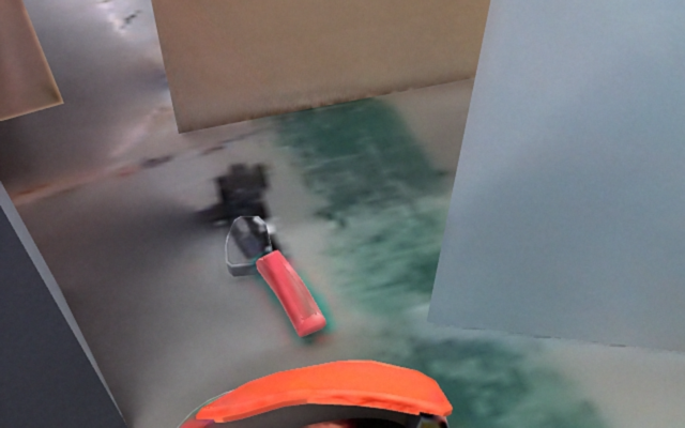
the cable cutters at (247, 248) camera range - 458 millimeters
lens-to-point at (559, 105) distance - 280 millimeters
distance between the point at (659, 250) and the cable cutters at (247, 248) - 281 millimeters
